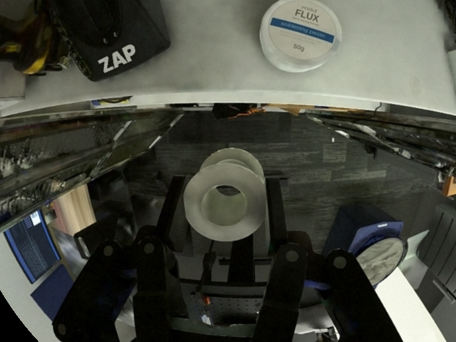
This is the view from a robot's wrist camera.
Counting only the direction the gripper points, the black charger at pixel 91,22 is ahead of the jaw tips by 3 inches.
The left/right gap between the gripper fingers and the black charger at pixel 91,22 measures 5 inches to the left.
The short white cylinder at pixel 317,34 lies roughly 4 inches from the fingertips.
